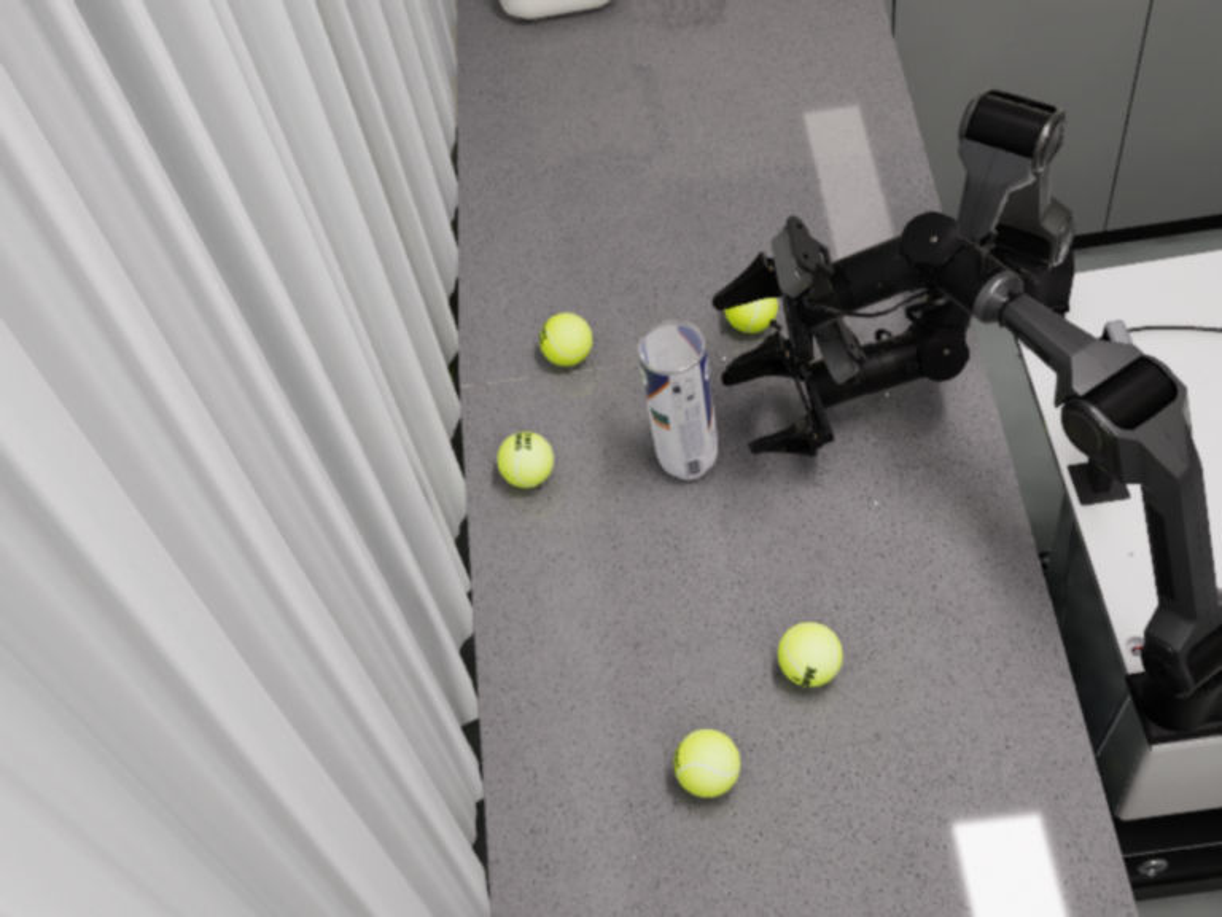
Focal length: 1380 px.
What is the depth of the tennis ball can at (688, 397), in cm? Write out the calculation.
True size ≈ 7.3 cm
Edge pixels: (647, 403), (712, 395)
Apparent size = sqrt((712 - 647)^2 + (403 - 395)^2) = 65 px
Distance from the camera = focal length * true size / apparent size = 1380 * 7.3 / 65 = 155.0 cm
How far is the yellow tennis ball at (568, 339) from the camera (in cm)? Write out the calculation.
True size ≈ 6.5 cm
Edge pixels: (539, 339), (591, 339)
Apparent size = 591 - 539 = 52 px
Distance from the camera = focal length * true size / apparent size = 1380 * 6.5 / 52 = 172.5 cm
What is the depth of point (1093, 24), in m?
2.384
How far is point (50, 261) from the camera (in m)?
0.634
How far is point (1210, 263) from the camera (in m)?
1.860
